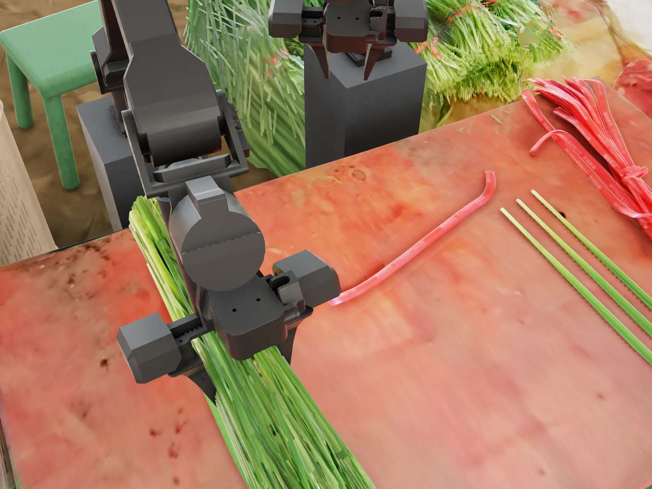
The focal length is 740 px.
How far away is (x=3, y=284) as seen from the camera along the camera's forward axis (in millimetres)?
818

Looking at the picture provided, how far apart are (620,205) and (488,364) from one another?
11.58 inches

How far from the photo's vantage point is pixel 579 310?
0.803 meters

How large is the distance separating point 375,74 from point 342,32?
0.988 ft

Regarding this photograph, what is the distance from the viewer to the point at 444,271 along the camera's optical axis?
839 millimetres

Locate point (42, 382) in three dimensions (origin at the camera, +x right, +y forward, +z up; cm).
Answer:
(-28.3, 73.5, -13.8)

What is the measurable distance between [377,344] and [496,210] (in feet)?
0.827

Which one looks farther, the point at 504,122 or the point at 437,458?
the point at 504,122

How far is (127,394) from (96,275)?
0.164 m

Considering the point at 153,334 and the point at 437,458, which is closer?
the point at 153,334

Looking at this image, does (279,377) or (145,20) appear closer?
(145,20)

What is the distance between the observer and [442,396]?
731 millimetres

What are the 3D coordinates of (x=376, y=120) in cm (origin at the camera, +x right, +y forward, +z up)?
(7.8, 114.9, 19.3)

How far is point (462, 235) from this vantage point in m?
0.878

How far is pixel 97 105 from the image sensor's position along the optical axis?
3.423 feet

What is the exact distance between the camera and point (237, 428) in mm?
606

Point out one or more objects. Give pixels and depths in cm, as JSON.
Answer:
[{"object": "green onion stalk", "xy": [615, 294], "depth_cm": 81.2}, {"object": "low stool", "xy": [53, 56], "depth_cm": 137.0}, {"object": "red tie strip", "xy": [340, 299], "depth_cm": 79.4}]

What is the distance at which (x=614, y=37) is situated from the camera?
1829 millimetres
